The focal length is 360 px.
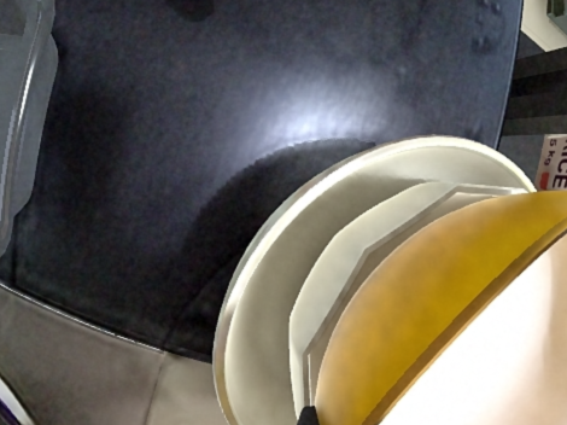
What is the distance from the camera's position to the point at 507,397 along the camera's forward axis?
0.425 feet

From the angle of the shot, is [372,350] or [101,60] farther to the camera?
[101,60]

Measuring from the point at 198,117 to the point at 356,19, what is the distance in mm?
93

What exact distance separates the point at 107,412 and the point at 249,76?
0.19m

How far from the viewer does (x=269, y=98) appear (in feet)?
0.52

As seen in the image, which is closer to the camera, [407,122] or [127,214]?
[127,214]

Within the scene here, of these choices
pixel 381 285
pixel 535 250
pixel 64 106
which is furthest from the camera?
pixel 64 106

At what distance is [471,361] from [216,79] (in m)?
0.17

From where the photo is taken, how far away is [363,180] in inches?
5.93

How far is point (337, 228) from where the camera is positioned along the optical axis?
0.16 meters

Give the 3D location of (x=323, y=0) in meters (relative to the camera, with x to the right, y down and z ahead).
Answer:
(0.020, -0.104, 0.154)

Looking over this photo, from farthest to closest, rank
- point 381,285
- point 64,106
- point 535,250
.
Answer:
point 64,106 → point 381,285 → point 535,250

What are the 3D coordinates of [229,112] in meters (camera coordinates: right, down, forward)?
(-0.024, -0.044, 0.154)

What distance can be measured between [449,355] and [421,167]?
8.1cm

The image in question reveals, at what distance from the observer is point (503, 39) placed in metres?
0.18

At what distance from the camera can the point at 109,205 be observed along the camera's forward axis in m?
0.15

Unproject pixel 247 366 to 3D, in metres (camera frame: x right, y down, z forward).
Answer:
(-0.015, 0.068, 0.146)

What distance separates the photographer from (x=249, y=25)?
0.489ft

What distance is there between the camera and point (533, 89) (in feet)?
1.96

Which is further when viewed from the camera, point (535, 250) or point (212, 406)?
point (212, 406)

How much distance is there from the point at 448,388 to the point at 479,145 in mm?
104

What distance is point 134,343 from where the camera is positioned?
15.4 cm

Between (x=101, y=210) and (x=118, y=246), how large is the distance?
18 mm
